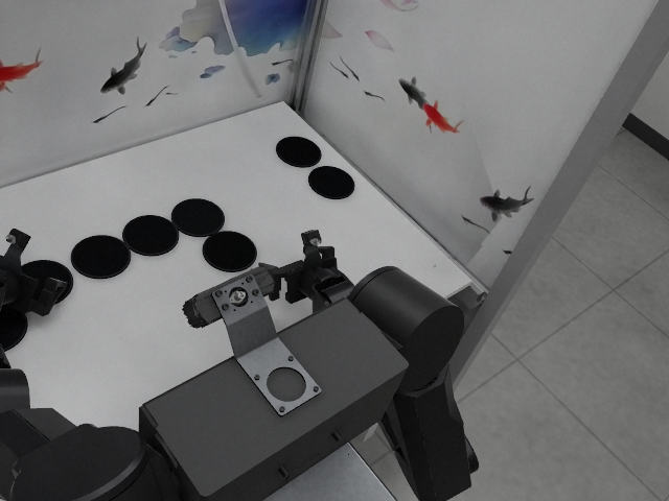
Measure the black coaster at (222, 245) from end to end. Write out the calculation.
Actual size ≈ 11.3 cm
Edge pixels: (202, 251), (256, 251)
Apparent size = 256 − 202 = 54 px
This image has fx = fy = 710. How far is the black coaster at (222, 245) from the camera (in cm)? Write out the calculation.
Depth = focal length × actual size / apparent size = 710 × 11.3 / 54 = 148.6 cm
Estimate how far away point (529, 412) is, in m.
2.268
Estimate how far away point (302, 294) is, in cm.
130.5
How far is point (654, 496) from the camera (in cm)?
215.8
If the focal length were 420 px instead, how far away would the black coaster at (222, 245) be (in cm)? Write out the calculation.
Depth = focal length × actual size / apparent size = 420 × 11.3 / 54 = 87.9 cm
